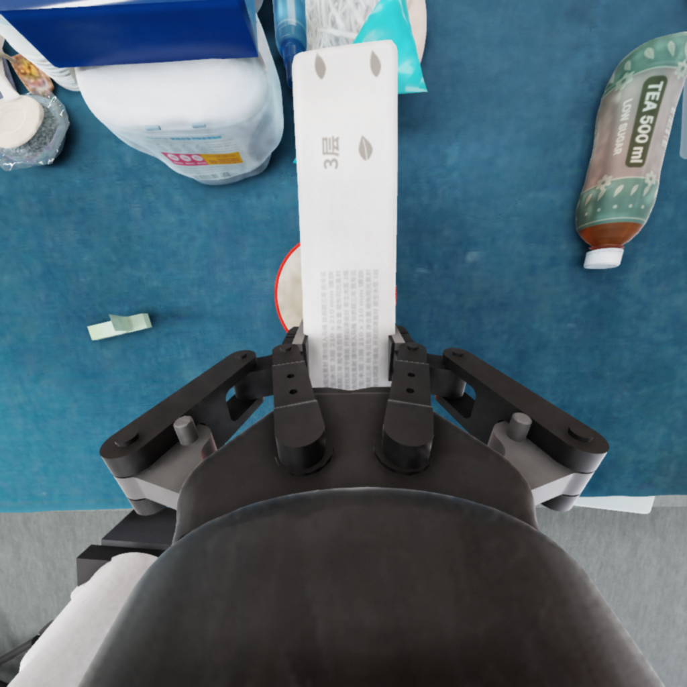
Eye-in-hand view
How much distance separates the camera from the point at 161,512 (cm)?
About 44.1 centimetres.
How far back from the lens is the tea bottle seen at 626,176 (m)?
0.274 metres, roughly.
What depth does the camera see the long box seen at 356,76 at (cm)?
The camera is 11.4 centimetres from the long box seen at 356,76.
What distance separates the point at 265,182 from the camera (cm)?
Somewhere near 32.3 centimetres.
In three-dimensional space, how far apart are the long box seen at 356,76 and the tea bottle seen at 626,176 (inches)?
~13.5 inches
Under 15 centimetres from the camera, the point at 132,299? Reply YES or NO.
NO.
